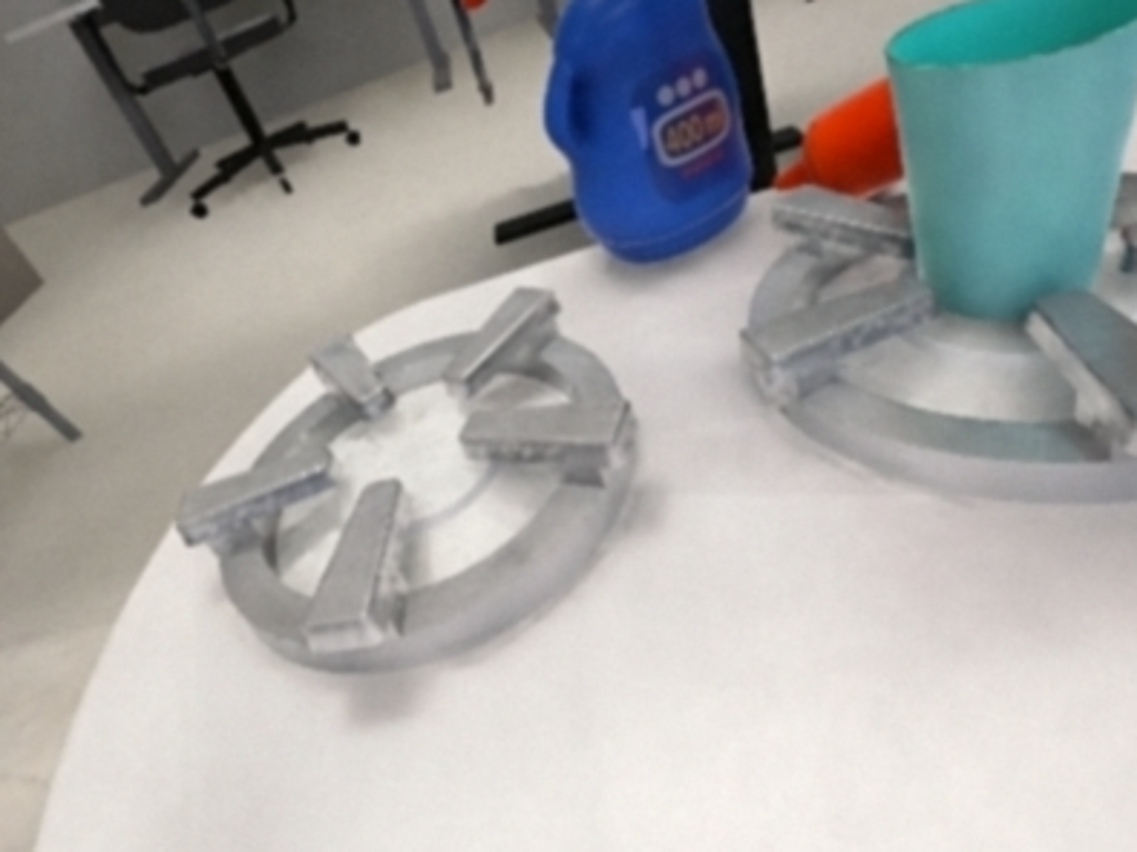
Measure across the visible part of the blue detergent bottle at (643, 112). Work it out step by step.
True size ≈ 7.0 cm
Edges: (556, 147), (733, 78)
Size in the image = √((733 − 556)² + (147 − 78)²) = 190 px
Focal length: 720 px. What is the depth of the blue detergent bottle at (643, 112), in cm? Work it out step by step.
Depth = focal length × true size / size in the image = 720 × 7.0 / 190 = 26.5 cm
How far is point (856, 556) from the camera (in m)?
0.157
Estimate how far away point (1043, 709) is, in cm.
12.3
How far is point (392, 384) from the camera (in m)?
0.270
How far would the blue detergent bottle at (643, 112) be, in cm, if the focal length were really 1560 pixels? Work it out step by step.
Depth = focal length × true size / size in the image = 1560 × 7.0 / 190 = 57.5 cm
